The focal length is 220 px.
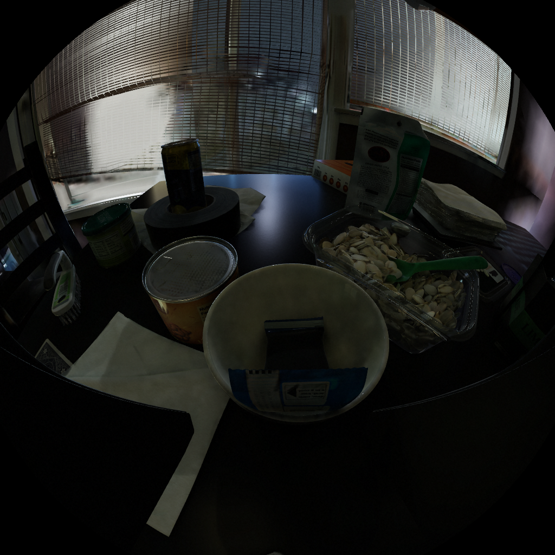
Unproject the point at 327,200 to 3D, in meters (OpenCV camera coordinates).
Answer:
(0.107, -0.165, 0.437)

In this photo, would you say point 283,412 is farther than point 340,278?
No

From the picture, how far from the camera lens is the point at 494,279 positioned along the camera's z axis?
10.12 inches

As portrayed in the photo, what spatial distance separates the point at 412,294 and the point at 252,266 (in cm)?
18.5

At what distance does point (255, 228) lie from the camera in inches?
13.25

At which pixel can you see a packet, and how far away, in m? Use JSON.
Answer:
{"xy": [288, 367], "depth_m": 0.126}

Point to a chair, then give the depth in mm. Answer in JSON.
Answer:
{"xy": [68, 239], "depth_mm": 461}

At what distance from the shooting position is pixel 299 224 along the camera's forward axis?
35.1 cm

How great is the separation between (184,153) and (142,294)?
0.613 feet

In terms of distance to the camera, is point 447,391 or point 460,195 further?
point 460,195

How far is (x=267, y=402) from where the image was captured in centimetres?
7.5

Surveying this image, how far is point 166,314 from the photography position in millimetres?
154

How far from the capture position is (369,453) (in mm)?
112

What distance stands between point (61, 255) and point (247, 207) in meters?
0.326

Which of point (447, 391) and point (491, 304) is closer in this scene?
point (447, 391)

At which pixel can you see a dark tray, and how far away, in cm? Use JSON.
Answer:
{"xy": [430, 225], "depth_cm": 31.1}

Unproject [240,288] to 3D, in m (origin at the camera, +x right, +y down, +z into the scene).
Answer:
(-0.027, 0.008, 0.155)

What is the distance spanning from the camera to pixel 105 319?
0.192 meters

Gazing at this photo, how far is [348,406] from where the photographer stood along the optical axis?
0.087 meters

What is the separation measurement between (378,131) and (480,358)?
35.7 centimetres
